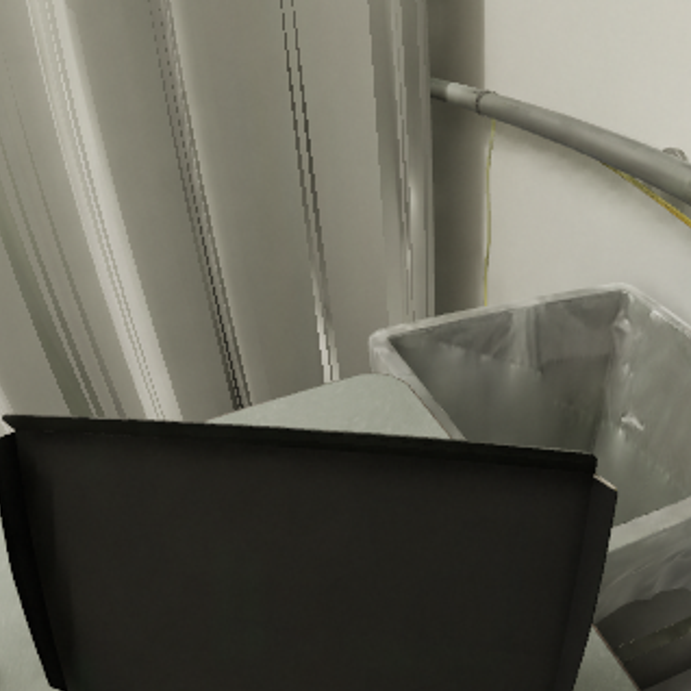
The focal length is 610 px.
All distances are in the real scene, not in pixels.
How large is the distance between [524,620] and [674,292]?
59.8cm

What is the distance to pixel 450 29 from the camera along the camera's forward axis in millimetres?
1119

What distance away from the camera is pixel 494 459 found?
0.685ft

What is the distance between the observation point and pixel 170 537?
24.7 centimetres

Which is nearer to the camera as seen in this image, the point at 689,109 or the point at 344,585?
the point at 344,585

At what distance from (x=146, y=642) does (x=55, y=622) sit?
0.06 metres

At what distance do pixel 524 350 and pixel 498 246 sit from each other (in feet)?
1.56

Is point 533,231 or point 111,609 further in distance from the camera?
point 533,231

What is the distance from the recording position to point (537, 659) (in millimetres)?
212

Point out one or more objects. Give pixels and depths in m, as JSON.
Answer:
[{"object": "black box", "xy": [283, 531], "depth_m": 0.233}]

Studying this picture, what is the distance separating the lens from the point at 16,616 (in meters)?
0.36

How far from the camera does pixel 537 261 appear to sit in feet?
3.31

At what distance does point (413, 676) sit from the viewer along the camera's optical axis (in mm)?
226

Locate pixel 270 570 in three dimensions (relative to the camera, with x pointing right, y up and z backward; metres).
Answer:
(-0.031, -0.091, -0.236)

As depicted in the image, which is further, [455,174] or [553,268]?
[455,174]

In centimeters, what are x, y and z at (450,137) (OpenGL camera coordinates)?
(21.2, 44.8, -125.1)

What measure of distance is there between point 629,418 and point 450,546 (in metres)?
0.63

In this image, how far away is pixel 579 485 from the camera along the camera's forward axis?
205 mm
